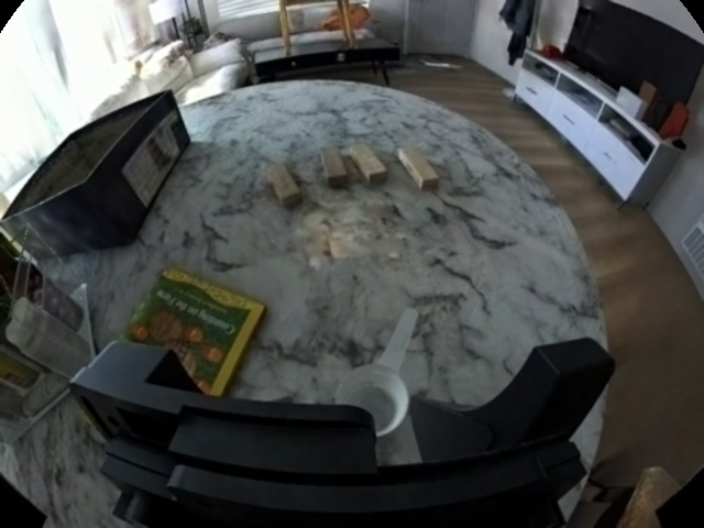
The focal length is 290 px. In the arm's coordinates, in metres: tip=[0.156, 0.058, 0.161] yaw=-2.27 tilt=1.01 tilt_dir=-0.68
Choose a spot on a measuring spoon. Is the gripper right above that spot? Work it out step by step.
Measuring spoon: pixel (389, 408)
Where the gripper would land: (354, 414)
Error right in the picture ≈ 0.027 m
Error up in the picture ≈ 0.003 m
Picture right, in the arm's axes = (cos(yaw), sin(yaw)) = (cos(-2.27), sin(-2.27)) = (-0.644, -0.765)
Picture up, in the arm's axes = (-sin(yaw), cos(yaw)) = (0.765, -0.644)
Move = error right × picture right + error up × picture up = 0.027 × (-0.644, -0.765) + 0.003 × (0.765, -0.644) = (-0.015, -0.023) m
Target = tip + move = (0.156, 0.058) + (-0.015, -0.023) = (0.141, 0.035) m
Length of the move = √((-0.015)² + (-0.023)²) = 0.027 m
Lined up (within 0.02 m)? 0.027 ≥ 0.02, so no
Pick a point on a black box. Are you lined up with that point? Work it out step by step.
Black box: pixel (75, 198)
Where the gripper would land: (354, 414)
Error right in the picture ≈ -0.330 m
Error up in the picture ≈ 0.178 m
Picture right, in the arm's axes = (cos(yaw), sin(yaw)) = (cos(-2.27), sin(-2.27)) = (-0.644, -0.765)
Picture up, in the arm's axes = (-sin(yaw), cos(yaw)) = (0.765, -0.644)
Move = error right × picture right + error up × picture up = -0.330 × (-0.644, -0.765) + 0.178 × (0.765, -0.644) = (0.349, 0.138) m
Target = tip + move = (0.156, 0.058) + (0.349, 0.138) = (0.505, 0.196) m
Length of the move = √(0.349² + 0.138²) = 0.375 m
Lined up (within 0.02 m)? 0.375 ≥ 0.02, so no
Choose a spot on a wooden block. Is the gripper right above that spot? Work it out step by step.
Wooden block: pixel (276, 179)
Where the gripper would land: (354, 414)
Error right in the picture ≈ -0.093 m
Error up in the picture ≈ 0.264 m
Picture right, in the arm's axes = (cos(yaw), sin(yaw)) = (cos(-2.27), sin(-2.27)) = (-0.644, -0.765)
Picture up, in the arm's axes = (-sin(yaw), cos(yaw)) = (0.765, -0.644)
Move = error right × picture right + error up × picture up = -0.093 × (-0.644, -0.765) + 0.264 × (0.765, -0.644) = (0.262, -0.099) m
Target = tip + move = (0.156, 0.058) + (0.262, -0.099) = (0.418, -0.041) m
Length of the move = √(0.262² + (-0.099)²) = 0.280 m
Lined up (within 0.02 m)? 0.280 ≥ 0.02, so no
